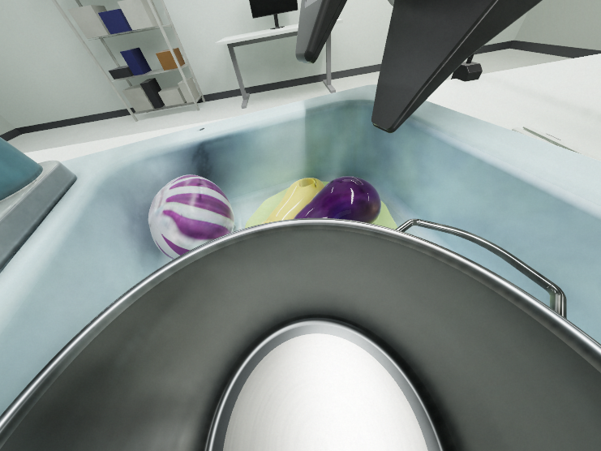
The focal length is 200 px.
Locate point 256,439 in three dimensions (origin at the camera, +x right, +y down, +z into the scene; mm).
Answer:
(-17, 82, 77)

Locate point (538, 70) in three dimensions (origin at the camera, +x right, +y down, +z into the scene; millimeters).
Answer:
(502, -328, 419)

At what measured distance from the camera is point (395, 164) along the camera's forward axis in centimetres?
13.1

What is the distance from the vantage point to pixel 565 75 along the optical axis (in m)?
0.38

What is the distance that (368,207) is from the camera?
0.11m

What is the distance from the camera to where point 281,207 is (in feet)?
0.45

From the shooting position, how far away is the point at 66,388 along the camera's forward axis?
0.121 ft

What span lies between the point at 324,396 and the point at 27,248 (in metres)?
0.13

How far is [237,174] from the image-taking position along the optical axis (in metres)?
0.15

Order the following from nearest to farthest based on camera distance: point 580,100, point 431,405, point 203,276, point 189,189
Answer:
point 203,276, point 431,405, point 189,189, point 580,100

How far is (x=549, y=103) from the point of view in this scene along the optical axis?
0.32m

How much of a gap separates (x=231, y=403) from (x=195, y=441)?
0.051 ft

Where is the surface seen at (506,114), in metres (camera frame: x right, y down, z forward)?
(0.320, -0.173, 0.309)

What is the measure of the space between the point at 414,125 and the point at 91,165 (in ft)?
0.61

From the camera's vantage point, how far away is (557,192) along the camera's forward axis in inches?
2.52

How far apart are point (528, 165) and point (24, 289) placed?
0.17 m

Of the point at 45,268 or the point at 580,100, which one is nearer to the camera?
the point at 45,268

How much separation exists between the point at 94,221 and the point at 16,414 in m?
0.09

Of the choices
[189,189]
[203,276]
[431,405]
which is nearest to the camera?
[203,276]

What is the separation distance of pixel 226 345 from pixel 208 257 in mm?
50

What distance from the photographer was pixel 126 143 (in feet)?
1.41

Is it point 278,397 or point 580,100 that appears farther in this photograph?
point 580,100
